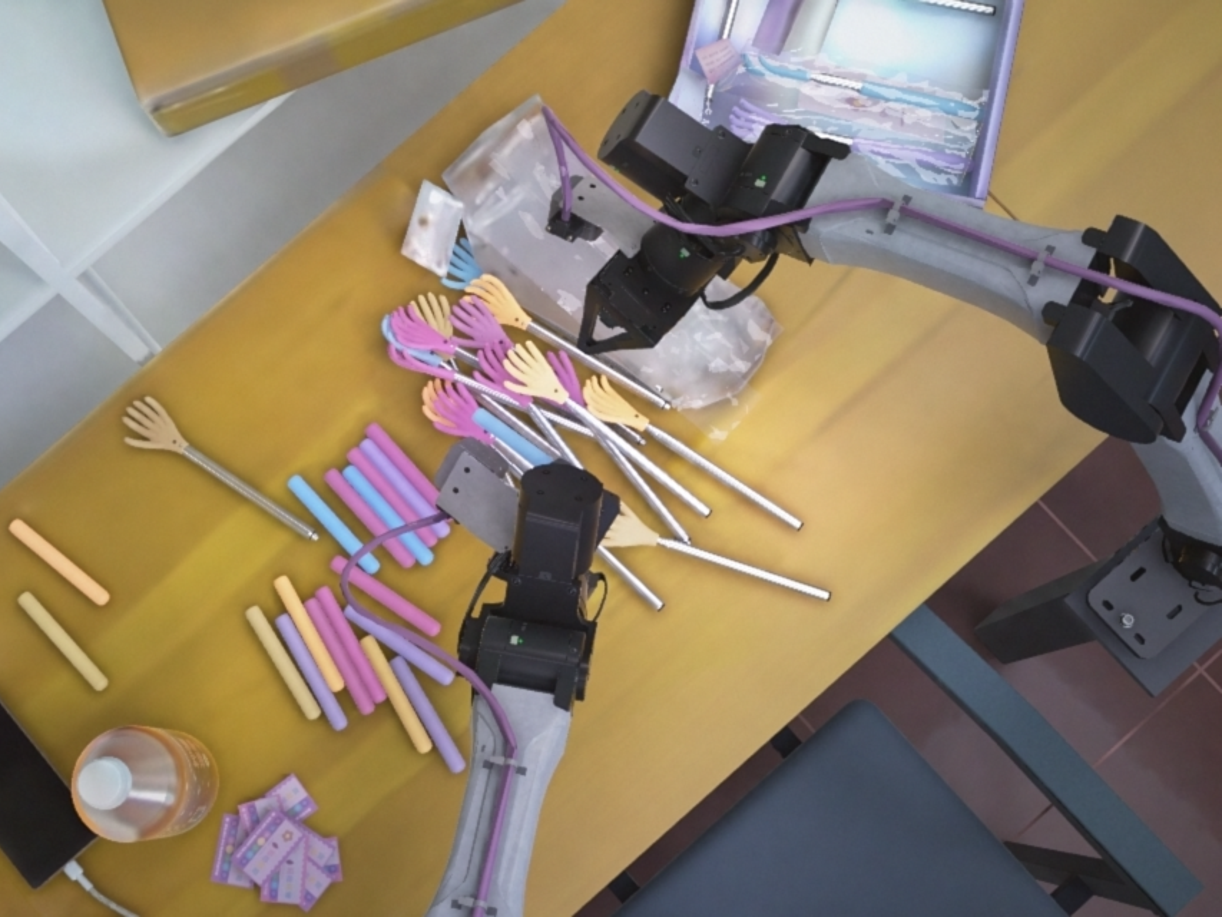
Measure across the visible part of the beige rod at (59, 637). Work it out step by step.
Physical size ≈ 10.9 cm
Opposite edges: (21, 594), (104, 687)
Size in pixels = √((104 - 21)² + (687 - 594)²) = 125 px
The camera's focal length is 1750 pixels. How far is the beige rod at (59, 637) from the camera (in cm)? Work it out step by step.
Distance from the camera = focal length × physical size / size in pixels = 1750 × 10.9 / 125 = 152.6 cm
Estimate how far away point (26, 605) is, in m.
1.49
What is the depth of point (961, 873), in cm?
168.7
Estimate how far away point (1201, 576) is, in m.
1.29
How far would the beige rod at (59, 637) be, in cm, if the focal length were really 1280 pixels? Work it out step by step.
Distance from the camera = focal length × physical size / size in pixels = 1280 × 10.9 / 125 = 111.6 cm
